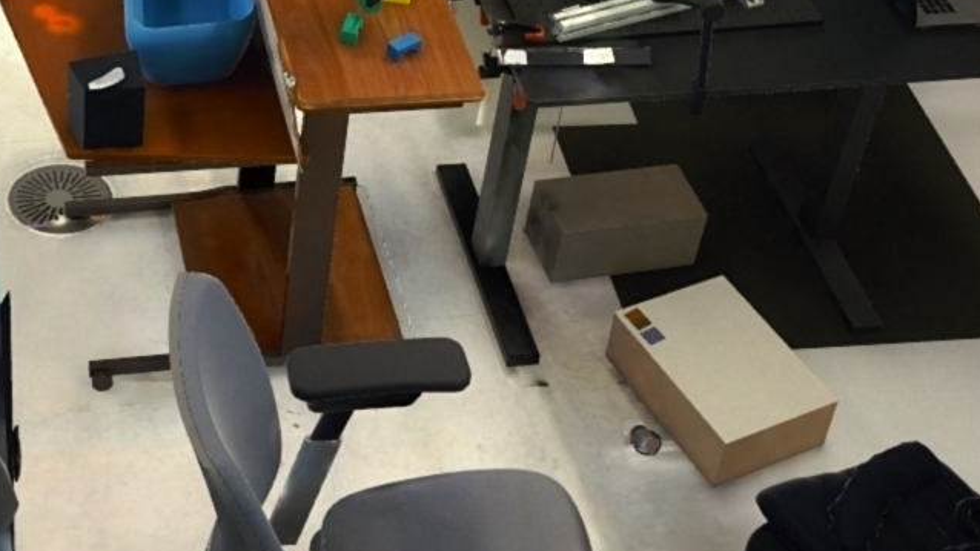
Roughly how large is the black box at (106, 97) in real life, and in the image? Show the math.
Physical size ≈ 16.8 cm
Edges: (106, 55), (106, 148)
Apparent size = 148 - 55 = 93 px
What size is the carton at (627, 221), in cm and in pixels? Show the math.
Physical size ≈ 39.5 cm
Edges: (525, 233), (706, 212)
Apparent size = √((706 - 525)² + (233 - 212)²) = 182 px
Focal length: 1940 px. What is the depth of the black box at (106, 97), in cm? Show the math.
Distance from the camera = focal length · physical size / apparent size = 1940 · 16.8 / 93 = 350.5 cm
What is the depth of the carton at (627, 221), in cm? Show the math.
Distance from the camera = focal length · physical size / apparent size = 1940 · 39.5 / 182 = 421.0 cm
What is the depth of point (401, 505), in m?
2.947
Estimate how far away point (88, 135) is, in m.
3.443
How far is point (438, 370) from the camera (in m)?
2.843
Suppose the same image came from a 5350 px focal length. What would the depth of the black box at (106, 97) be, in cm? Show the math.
Distance from the camera = focal length · physical size / apparent size = 5350 · 16.8 / 93 = 966.5 cm
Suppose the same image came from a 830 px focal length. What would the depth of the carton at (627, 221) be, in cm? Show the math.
Distance from the camera = focal length · physical size / apparent size = 830 · 39.5 / 182 = 180.1 cm
